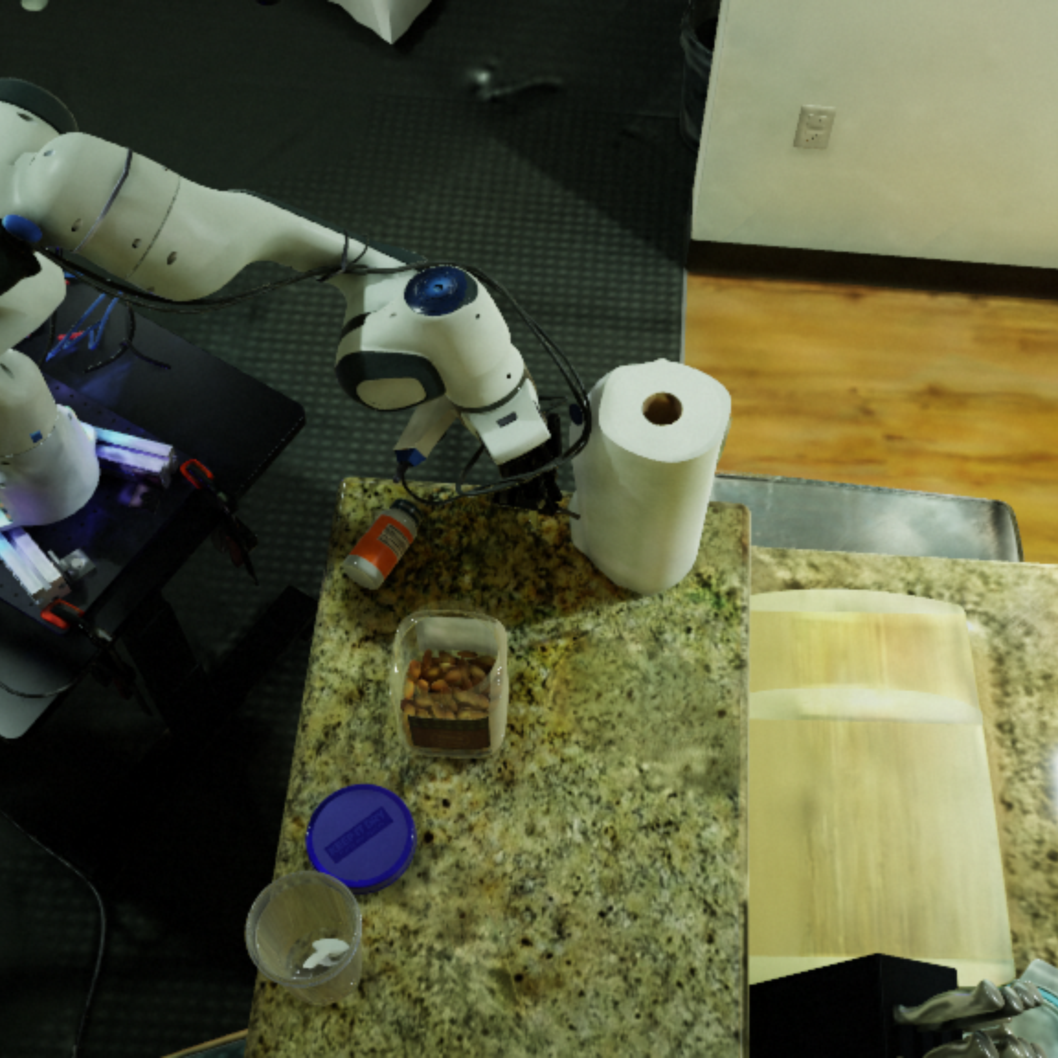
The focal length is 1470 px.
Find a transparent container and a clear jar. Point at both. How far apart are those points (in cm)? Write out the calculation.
Transparent container: at (276, 939), depth ≈ 142.8 cm
Clear jar: at (447, 640), depth ≈ 161.9 cm
Gap across the image ≈ 31.0 cm
Depth gap = 161.9 − 142.8 = 19.1 cm
Total distance = √(gap across the image² + depth gap²) = √(31.0² + 19.1²) = 36.4 cm
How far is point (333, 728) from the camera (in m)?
1.621
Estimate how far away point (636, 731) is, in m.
1.646
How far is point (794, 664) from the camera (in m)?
1.801
